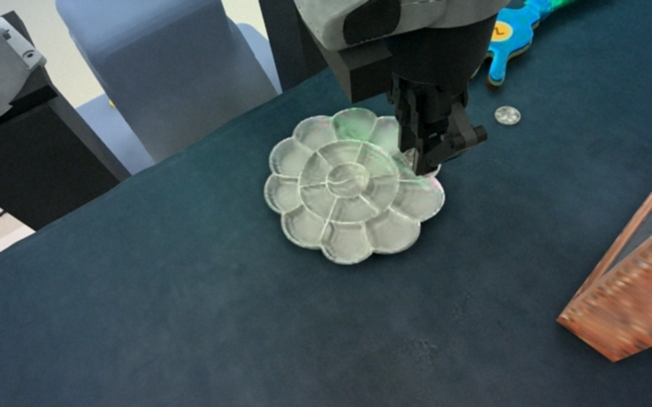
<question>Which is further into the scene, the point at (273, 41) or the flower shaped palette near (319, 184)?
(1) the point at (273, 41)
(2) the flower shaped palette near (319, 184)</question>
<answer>(1) the point at (273, 41)</answer>
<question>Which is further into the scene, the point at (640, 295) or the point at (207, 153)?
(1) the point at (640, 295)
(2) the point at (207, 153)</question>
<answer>(2) the point at (207, 153)</answer>
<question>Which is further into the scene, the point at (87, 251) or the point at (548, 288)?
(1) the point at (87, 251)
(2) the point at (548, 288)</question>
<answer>(1) the point at (87, 251)</answer>
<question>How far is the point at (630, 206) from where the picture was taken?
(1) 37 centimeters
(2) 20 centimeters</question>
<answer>(1) 37 centimeters</answer>
